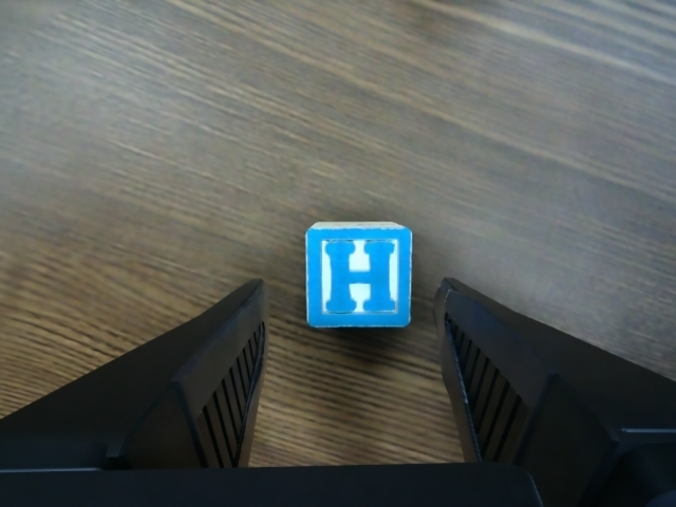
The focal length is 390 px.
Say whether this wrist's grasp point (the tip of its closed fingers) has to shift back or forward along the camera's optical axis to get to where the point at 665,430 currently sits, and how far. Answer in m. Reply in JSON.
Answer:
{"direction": "back", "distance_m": 0.077}

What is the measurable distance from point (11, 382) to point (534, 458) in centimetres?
17.9

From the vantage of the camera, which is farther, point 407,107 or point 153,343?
point 407,107

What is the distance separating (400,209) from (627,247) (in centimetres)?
8.3

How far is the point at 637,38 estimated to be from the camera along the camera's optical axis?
5.18 inches

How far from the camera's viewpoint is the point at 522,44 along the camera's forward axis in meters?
0.13

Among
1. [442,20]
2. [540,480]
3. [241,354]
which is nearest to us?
[540,480]

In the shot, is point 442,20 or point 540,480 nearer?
point 540,480

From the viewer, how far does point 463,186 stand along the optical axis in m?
0.14

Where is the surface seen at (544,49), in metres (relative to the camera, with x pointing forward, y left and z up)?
(0.132, -0.070, 0.069)

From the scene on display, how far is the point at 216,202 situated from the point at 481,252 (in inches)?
3.82

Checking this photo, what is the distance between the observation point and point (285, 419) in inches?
5.92

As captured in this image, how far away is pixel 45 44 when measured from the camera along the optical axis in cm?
13.2

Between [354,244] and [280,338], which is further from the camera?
[280,338]

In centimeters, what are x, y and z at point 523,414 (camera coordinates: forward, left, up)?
(7.4, -3.5, -3.0)

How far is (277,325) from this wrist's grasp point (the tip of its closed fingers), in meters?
0.04

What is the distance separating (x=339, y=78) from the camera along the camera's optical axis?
5.26 inches

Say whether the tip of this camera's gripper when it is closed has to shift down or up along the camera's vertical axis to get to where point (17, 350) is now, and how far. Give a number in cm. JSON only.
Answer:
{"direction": "down", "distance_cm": 2.3}

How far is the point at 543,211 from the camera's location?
0.14 m

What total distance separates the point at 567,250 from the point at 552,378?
0.311 feet

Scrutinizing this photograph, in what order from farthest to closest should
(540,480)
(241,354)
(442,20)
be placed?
(442,20) > (241,354) > (540,480)

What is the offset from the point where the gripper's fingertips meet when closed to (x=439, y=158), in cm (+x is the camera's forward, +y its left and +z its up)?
(1.0, -3.1, 4.7)

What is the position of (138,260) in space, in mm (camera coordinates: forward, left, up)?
(142, 73, -2)

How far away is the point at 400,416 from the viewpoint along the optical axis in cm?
15.0

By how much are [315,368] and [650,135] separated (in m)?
0.14

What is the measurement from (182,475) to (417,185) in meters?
0.12

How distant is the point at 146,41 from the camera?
132 millimetres
